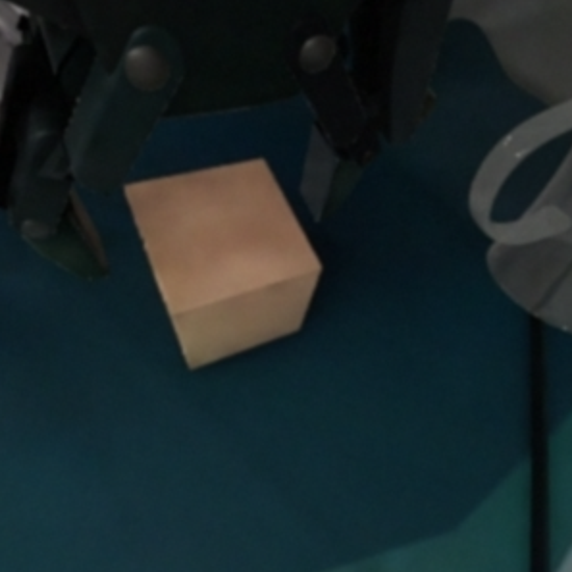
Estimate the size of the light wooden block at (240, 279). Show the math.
Actual size ≈ 8.2 cm
Edges: (201, 171), (264, 342)
Size in the image = √((264 - 201)² + (342 - 171)²) = 182 px
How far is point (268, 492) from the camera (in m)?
0.168
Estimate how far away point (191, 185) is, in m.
0.154
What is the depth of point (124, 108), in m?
0.069
